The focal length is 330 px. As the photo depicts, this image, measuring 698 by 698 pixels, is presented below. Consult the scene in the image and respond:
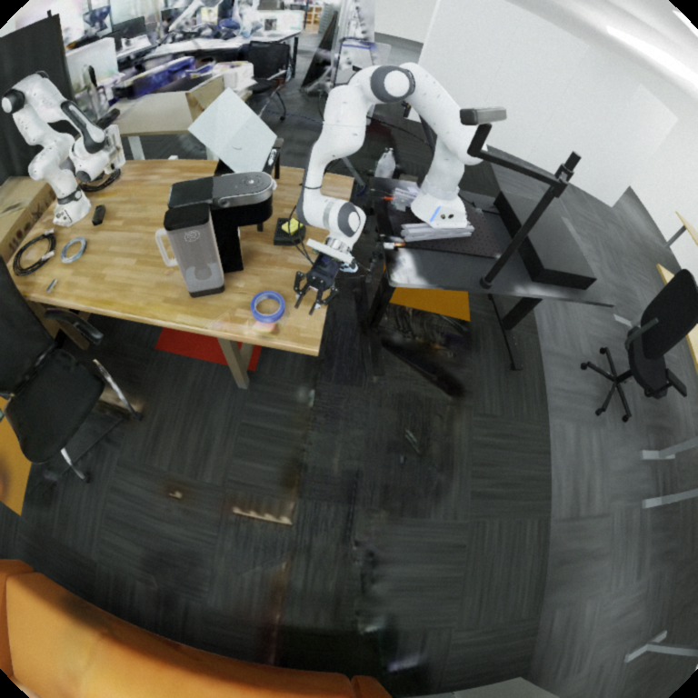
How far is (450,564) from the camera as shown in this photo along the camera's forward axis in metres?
1.33

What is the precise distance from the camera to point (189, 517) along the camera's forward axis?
1.26m

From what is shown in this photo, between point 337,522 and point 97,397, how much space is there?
1173mm

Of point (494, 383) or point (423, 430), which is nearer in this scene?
point (423, 430)

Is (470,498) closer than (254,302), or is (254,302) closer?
(254,302)

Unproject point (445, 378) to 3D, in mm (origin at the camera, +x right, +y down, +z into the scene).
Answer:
(553, 169, 1802)

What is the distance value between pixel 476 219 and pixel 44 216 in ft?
6.78

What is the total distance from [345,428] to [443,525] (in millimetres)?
714

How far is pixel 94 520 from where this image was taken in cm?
112.6

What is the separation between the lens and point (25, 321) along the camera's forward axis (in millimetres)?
863

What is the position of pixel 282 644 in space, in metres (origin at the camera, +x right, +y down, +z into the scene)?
(-0.307, 1.361, 1.042)

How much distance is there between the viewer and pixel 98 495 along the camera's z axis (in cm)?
118.9

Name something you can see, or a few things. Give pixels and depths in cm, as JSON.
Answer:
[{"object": "water tank", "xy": [185, 245], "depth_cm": 75.0}, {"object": "blue tape roll", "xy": [256, 299], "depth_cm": 95.1}, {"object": "chair", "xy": [59, 409], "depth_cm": 92.3}, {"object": "whiteboard", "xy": [228, 121], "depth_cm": 86.0}, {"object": "container", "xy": [201, 214], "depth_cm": 70.6}, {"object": "coffee machine", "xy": [243, 197], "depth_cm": 76.5}]

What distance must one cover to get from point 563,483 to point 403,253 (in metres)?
1.72

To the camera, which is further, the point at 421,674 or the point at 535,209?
the point at 421,674

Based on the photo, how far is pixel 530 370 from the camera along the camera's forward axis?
193.1cm

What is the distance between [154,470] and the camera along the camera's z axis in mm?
1321

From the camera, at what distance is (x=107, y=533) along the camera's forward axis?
1115 millimetres
